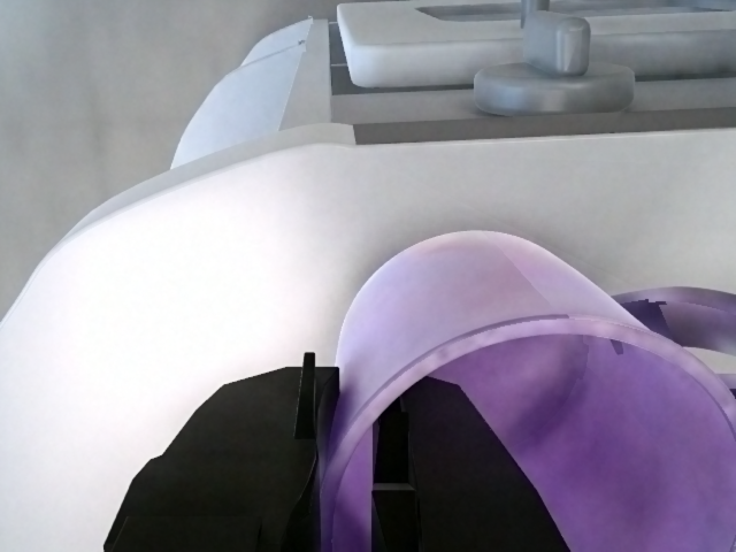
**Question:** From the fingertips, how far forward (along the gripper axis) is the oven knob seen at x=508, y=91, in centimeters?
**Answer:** 8.4 cm

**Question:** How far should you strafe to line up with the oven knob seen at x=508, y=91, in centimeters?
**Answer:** 3.3 cm to the right

